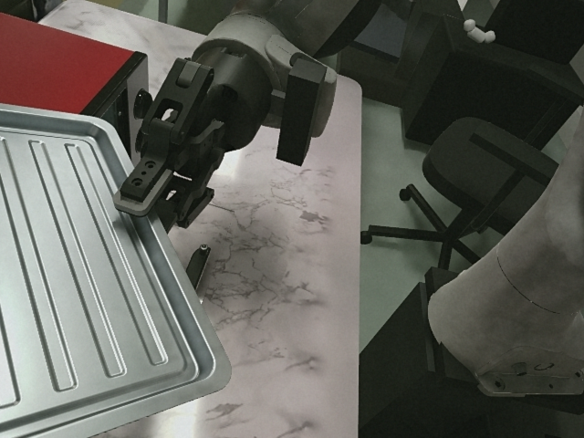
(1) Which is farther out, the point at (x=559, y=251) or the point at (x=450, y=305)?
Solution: point at (x=450, y=305)
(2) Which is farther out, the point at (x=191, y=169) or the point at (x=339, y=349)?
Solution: point at (x=339, y=349)
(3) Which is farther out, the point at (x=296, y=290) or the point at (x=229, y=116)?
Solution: point at (x=296, y=290)
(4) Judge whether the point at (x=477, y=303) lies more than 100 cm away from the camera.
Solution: No
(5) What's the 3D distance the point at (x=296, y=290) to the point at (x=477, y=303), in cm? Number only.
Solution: 22.8
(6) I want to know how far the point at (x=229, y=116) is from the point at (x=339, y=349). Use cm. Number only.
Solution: 33.4
